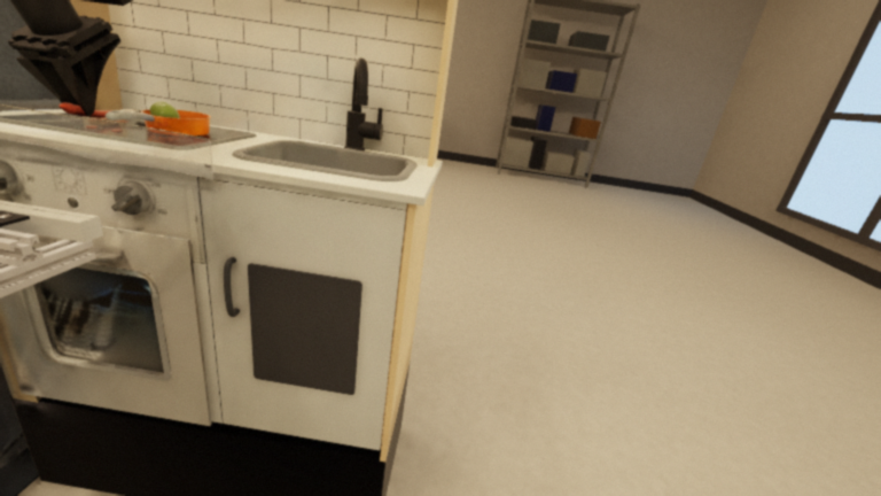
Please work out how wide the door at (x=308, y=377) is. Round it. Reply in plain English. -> It measures about 26 cm.
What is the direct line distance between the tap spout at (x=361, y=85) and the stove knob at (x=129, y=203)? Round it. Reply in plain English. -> I get 34 cm.
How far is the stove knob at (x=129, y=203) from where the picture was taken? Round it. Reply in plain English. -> I'd say 48 cm.
